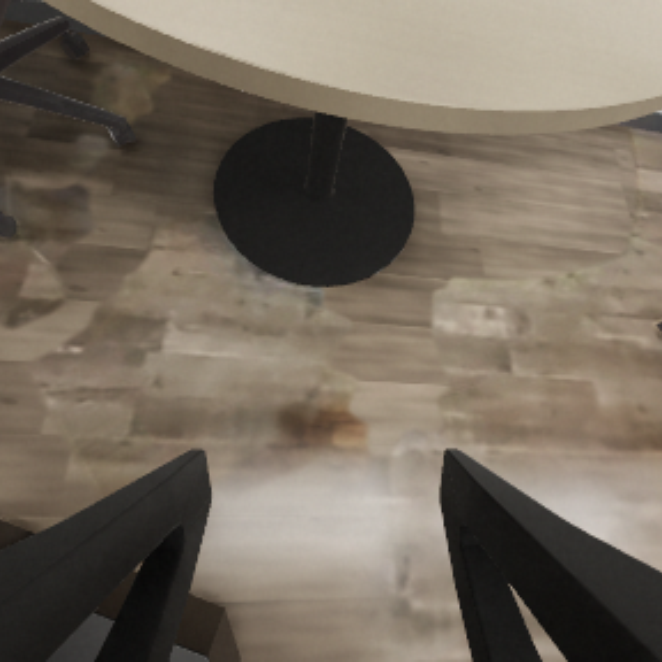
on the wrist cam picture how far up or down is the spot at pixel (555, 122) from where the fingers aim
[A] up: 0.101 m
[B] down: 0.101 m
A
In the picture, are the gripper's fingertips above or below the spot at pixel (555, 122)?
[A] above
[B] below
B
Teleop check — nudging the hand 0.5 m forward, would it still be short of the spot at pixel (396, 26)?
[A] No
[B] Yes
A
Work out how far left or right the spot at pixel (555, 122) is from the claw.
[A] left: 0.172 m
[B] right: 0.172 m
B
